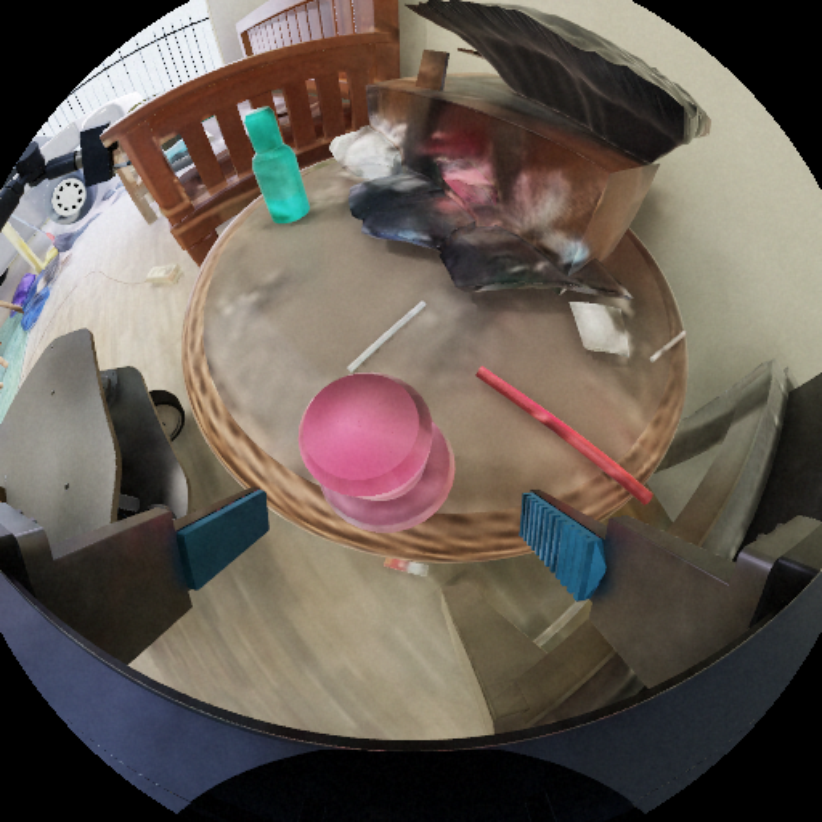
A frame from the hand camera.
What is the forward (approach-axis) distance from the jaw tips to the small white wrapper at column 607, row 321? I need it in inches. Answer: 3.8in.
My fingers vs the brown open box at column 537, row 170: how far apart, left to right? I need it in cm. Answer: 9.2cm right.
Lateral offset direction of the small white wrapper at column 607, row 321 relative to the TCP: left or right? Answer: Right.
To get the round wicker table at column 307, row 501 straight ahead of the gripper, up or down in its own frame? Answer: Down.
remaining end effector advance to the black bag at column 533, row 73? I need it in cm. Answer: 3.2cm.
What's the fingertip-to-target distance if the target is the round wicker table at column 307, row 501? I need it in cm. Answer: 9.4cm.
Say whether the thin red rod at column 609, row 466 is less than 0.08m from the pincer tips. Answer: No.
